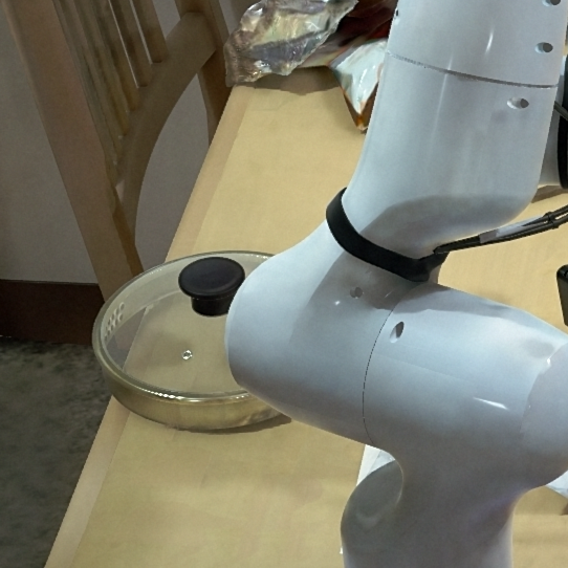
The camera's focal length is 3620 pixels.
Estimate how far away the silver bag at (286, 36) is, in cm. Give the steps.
Real size ≈ 6.9 cm
Opposite edges: (257, 3), (306, 58)
Size in the image = √((306 − 257)² + (58 − 3)²) = 74 px
Depth = focal length × real size / size in the image = 3620 × 6.9 / 74 = 337.5 cm
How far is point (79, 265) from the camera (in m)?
4.216
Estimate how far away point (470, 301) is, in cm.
225.1
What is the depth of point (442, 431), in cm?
221.9
